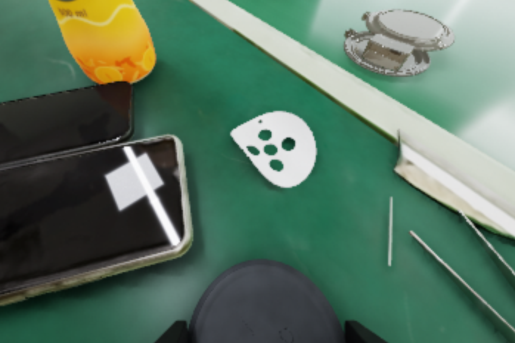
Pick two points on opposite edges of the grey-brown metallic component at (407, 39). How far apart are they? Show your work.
Physical span ≈ 8.8 cm
Endpoints: (370, 39), (454, 39)
Apparent span = 454 − 370 = 84 px
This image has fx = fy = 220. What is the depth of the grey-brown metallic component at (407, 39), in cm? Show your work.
Depth = focal length × physical span / apparent span = 220 × 8.8 / 84 = 23.0 cm
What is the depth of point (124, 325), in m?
0.103
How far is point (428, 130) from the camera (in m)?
0.168
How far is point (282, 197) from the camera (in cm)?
14.1
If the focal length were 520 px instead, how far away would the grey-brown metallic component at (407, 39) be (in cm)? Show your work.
Depth = focal length × physical span / apparent span = 520 × 8.8 / 84 = 54.5 cm
